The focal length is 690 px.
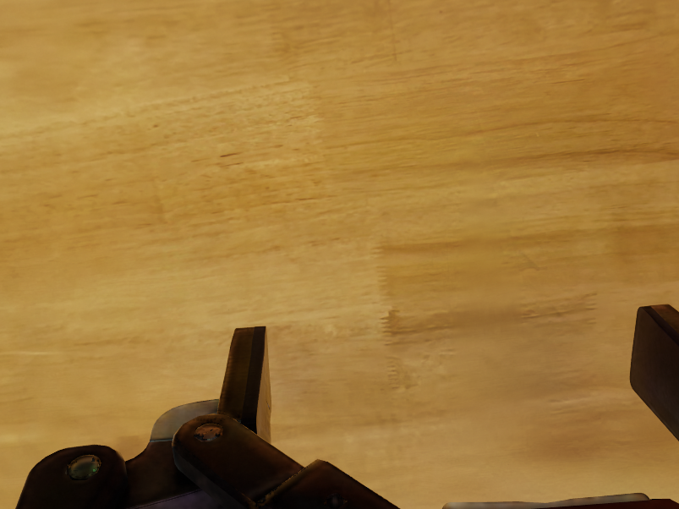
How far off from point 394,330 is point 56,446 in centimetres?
26.4

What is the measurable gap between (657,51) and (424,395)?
254mm

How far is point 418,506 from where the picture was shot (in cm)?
49.6

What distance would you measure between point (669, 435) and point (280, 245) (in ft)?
0.941

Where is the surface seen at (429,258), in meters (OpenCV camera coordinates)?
(0.056, 0.002, 0.433)

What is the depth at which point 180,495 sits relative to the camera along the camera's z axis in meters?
0.106

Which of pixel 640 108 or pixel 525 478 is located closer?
pixel 640 108

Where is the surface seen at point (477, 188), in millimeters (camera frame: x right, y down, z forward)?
(83, -40, 416)

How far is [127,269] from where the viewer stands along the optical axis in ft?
1.482

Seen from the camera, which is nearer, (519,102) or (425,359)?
(519,102)

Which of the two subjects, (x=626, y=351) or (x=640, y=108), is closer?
(x=640, y=108)

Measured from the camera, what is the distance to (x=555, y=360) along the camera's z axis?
0.450m

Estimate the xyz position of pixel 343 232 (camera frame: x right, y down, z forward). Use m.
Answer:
(0.003, -0.014, 0.432)

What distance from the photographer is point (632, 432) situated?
1.519ft

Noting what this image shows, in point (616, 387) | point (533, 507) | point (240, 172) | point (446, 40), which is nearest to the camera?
point (533, 507)

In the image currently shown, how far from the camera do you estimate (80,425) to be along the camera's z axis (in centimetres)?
49.6

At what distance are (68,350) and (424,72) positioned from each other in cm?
30.4

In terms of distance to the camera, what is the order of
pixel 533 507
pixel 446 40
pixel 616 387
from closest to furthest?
1. pixel 533 507
2. pixel 446 40
3. pixel 616 387

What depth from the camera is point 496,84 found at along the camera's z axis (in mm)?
394

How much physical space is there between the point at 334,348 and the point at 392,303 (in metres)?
0.051

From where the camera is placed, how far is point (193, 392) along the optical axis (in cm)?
47.9

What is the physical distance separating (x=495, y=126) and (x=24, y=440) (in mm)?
398

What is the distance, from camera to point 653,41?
38.0cm
